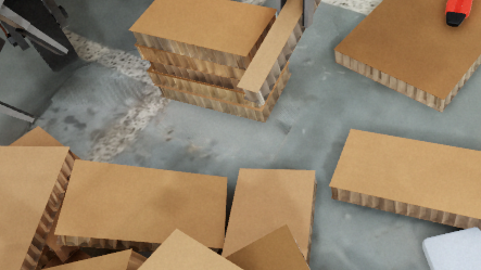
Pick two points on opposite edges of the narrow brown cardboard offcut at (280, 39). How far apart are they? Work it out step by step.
True span ≈ 3.7 cm
Opposite edges: (268, 32), (295, 48)
Apparent span = √((295 - 268)² + (48 - 32)²) = 31 px
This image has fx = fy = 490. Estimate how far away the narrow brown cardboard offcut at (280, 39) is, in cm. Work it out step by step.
Depth = focal length × true span / apparent span = 490 × 3.7 / 31 = 58.5 cm
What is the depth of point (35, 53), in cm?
86.4
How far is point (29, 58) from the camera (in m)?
0.858
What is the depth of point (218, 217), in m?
0.581
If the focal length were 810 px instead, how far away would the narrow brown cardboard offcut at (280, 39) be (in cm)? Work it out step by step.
Depth = focal length × true span / apparent span = 810 × 3.7 / 31 = 96.7 cm
